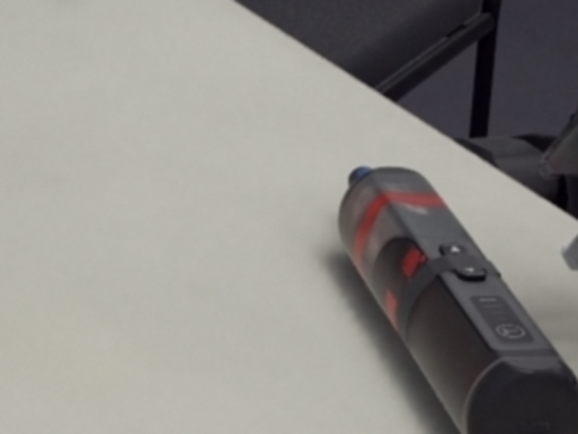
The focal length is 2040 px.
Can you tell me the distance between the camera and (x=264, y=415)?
0.57 metres

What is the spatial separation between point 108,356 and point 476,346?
0.362 ft

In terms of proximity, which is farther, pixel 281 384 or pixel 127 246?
pixel 127 246

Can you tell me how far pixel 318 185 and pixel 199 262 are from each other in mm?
90

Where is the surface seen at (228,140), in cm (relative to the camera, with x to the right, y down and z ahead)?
(-2.3, -2.9, 77.6)

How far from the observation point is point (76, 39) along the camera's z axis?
2.872 ft

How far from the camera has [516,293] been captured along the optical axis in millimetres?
666

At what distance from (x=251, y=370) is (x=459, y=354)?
0.07 meters

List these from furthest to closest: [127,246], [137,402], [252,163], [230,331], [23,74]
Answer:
[23,74] → [252,163] → [127,246] → [230,331] → [137,402]

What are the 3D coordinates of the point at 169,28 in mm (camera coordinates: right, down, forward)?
(-53, -83, 904)

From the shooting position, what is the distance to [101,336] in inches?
23.84

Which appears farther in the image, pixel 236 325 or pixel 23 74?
pixel 23 74

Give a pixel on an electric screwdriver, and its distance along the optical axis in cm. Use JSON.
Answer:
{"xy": [456, 282], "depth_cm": 59.0}

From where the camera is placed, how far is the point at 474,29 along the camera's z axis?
7.138ft

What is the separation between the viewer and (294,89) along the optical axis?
33.14 inches

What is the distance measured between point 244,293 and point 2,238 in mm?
84

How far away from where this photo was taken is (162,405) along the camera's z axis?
56.8cm

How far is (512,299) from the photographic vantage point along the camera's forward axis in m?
0.58
